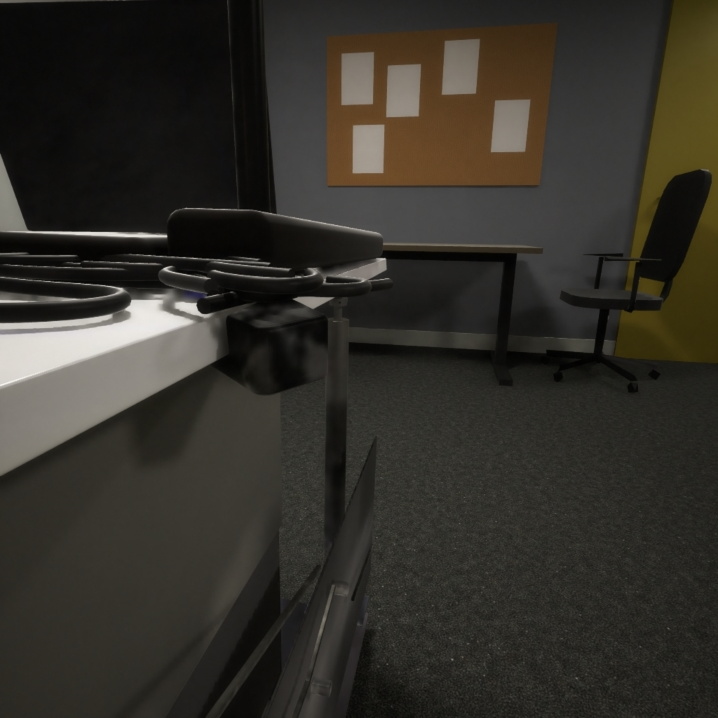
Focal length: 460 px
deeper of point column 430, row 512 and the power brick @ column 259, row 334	point column 430, row 512
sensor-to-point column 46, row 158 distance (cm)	51.4
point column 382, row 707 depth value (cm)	78.3
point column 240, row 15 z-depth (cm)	32.9
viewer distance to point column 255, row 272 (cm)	22.7
